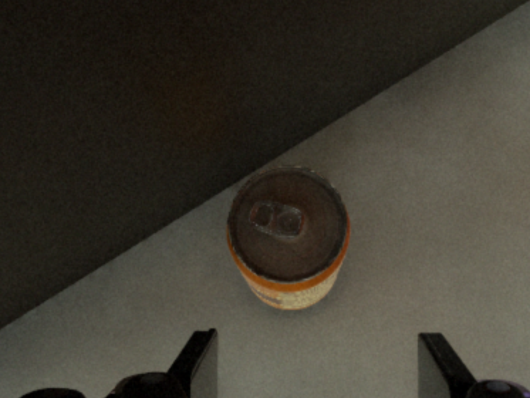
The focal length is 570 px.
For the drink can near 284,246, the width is 6 cm.
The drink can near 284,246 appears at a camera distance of 25 cm.
